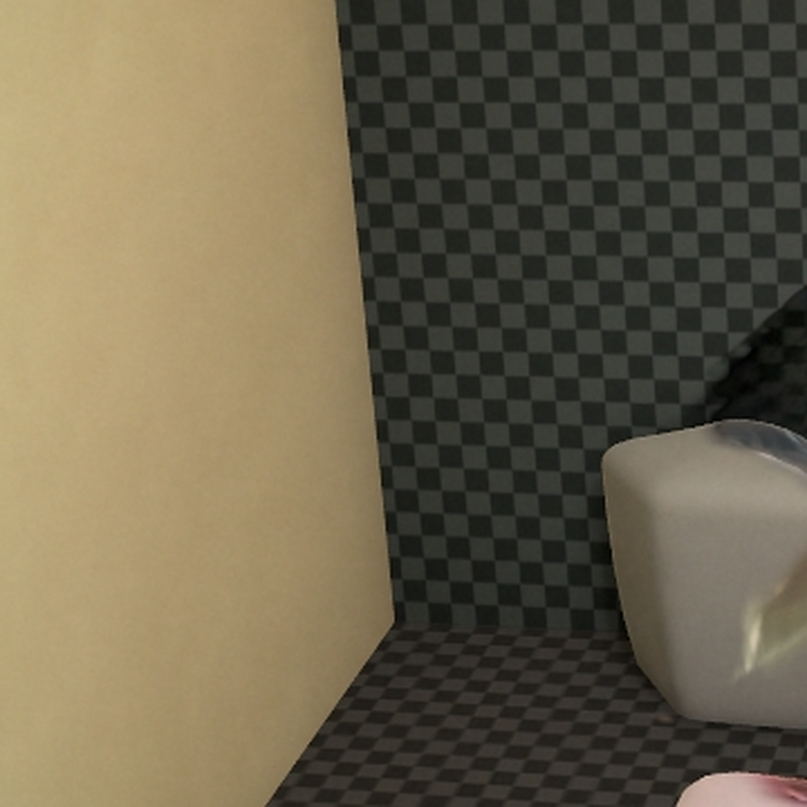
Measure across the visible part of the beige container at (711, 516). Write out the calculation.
Real size ≈ 21.3 cm
Edge pixels: (723, 421), (761, 726)
Apparent size = √((761 - 723)² + (726 - 421)²) = 307 px
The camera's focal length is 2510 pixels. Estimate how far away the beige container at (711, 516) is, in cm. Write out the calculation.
Distance from the camera = focal length · real size / apparent size = 2510 · 21.3 / 307 = 174.1 cm
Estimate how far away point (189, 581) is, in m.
1.526
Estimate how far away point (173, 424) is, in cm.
149.6
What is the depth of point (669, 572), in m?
1.710
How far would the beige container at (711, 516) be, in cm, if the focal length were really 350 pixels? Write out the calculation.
Distance from the camera = focal length · real size / apparent size = 350 · 21.3 / 307 = 24.3 cm
